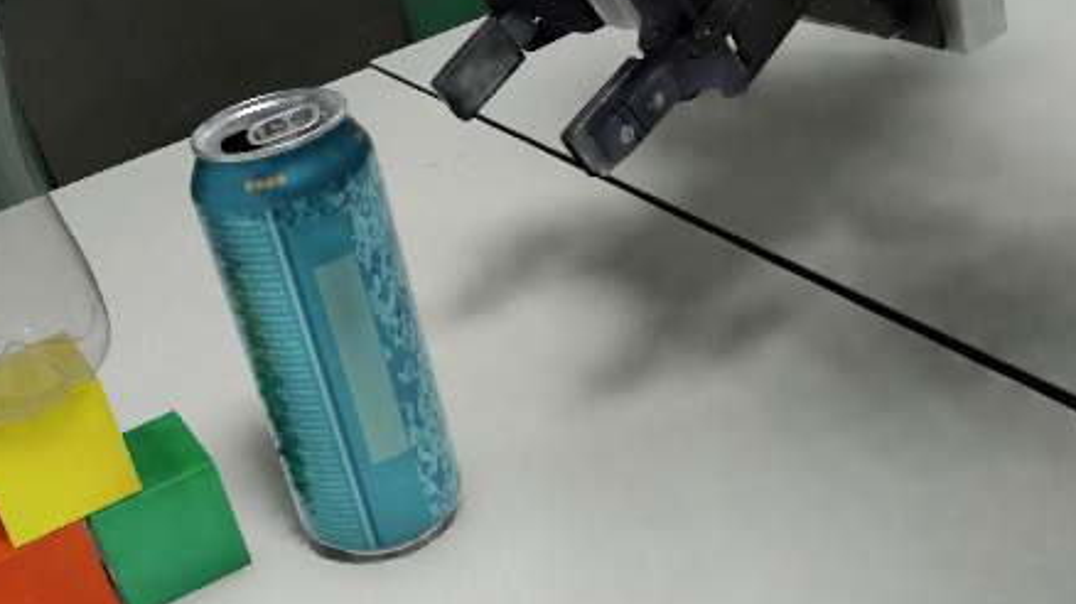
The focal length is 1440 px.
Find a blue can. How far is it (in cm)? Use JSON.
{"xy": [286, 158], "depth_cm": 46.0}
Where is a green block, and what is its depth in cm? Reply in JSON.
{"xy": [178, 472], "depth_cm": 52.9}
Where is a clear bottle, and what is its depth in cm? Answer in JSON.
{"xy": [11, 335], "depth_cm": 46.6}
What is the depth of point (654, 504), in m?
0.529
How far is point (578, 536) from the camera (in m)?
0.523
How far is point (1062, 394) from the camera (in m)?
0.533
